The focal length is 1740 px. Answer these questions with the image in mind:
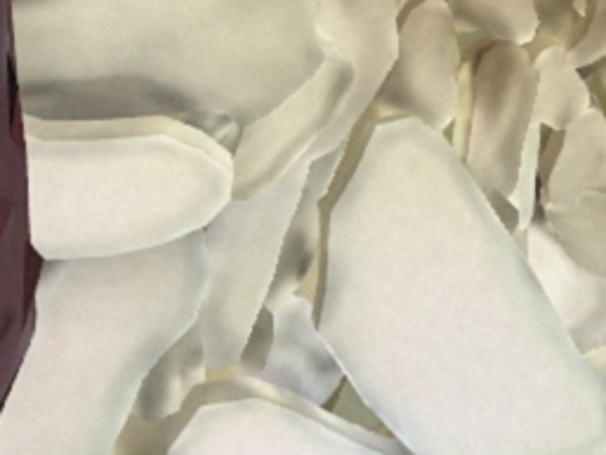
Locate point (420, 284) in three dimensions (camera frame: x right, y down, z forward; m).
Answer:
(0.011, 0.005, 0.158)

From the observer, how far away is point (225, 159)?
0.124 meters

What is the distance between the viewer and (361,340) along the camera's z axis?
6.22 inches

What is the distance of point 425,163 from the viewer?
6.10 inches

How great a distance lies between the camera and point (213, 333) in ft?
0.509

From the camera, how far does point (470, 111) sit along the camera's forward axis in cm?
15.6

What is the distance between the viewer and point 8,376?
0.078 metres

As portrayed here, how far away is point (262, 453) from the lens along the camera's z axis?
154 mm

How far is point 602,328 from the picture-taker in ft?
0.680

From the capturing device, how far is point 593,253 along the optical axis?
0.182 meters
